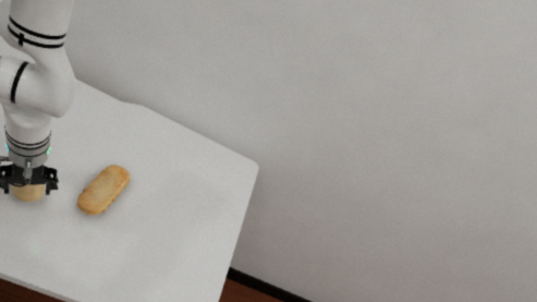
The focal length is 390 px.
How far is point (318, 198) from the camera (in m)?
1.349
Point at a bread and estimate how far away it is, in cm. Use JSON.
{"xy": [107, 184], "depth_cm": 91.7}
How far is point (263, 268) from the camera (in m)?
1.716
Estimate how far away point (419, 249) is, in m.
1.453
